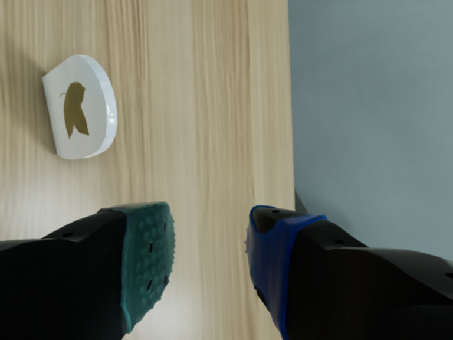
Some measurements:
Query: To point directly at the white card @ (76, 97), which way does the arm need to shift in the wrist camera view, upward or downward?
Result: Up.
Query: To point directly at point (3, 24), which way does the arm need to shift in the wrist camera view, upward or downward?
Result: Up.
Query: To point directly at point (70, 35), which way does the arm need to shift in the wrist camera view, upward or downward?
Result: Up.
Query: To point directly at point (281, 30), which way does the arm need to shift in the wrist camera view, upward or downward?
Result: Up.
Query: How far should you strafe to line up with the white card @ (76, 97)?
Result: Left by 0.086 m.
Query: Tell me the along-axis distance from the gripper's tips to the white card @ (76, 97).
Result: 0.108 m.
